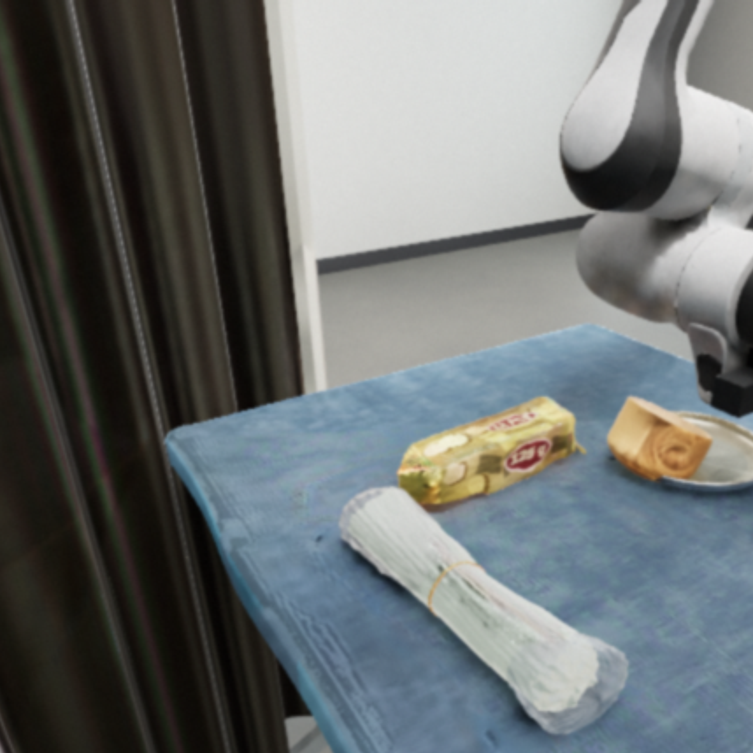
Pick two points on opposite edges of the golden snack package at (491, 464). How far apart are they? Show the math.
True span: about 6.4 cm
Edge pixels: (475, 421), (500, 489)
Span in pixels = sqrt((500 - 475)^2 + (489 - 421)^2) = 72 px
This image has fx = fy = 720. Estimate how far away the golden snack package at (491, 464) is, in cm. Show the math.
Depth = focal length * true span / span in pixels = 720 * 6.4 / 72 = 64.0 cm
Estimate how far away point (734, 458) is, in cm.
64.6
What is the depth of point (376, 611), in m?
0.482
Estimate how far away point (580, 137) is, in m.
0.515
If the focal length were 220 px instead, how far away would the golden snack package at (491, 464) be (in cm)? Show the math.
Depth = focal length * true span / span in pixels = 220 * 6.4 / 72 = 19.6 cm
